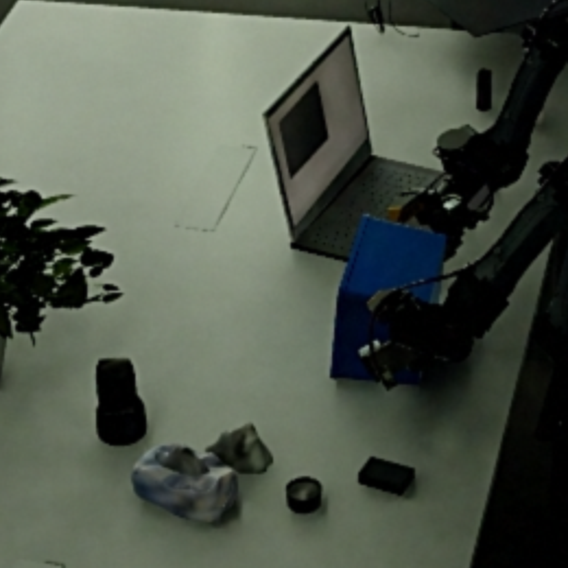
Tell me: pixel 186,136 or the small black desk fan @ 112,394, which is nearer the camera? Use a full sentence.
Between pixel 186,136 and the small black desk fan @ 112,394, the one that comes first in depth is the small black desk fan @ 112,394.
Quick one: depth of pixel 156,549 (feet)? Use a full sentence.
Relative to the camera, pixel 156,549 sits at a depth of 11.4 feet.
Order pixel 57,116 and the power bank @ 385,475 by distance to the camera: which is closest? Use a full sentence.
Between pixel 57,116 and the power bank @ 385,475, the one closer to the camera is the power bank @ 385,475.
Find the distance between pixel 372,523 and the camera. Report lengths in feet. Use a full sentence.
The range from the camera to pixel 372,523 is 11.5 feet.
how far away is pixel 549,204 from the camera in this shot
Report lengths in feet. Use a full sentence.
The depth of pixel 549,204 is 11.4 feet.
Checking: how far is pixel 234,51 from my camera right now (feet)? Use a full sentence.
Pixel 234,51 is at a depth of 15.6 feet.
